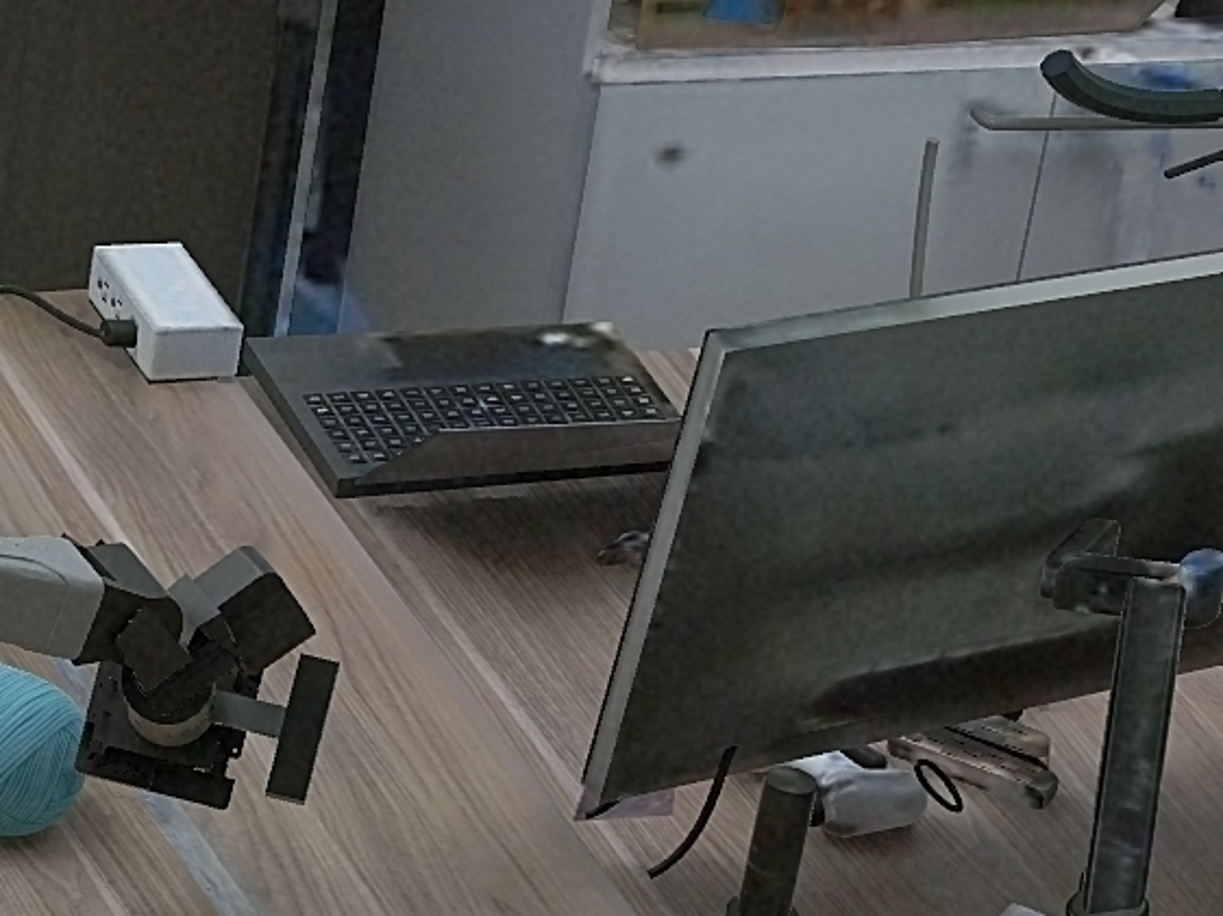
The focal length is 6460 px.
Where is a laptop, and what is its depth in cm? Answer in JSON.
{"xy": [421, 386], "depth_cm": 499.0}
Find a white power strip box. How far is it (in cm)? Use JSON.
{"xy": [209, 333], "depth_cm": 481.5}
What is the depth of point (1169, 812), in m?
4.61
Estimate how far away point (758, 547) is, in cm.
424.6
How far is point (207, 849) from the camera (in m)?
4.27
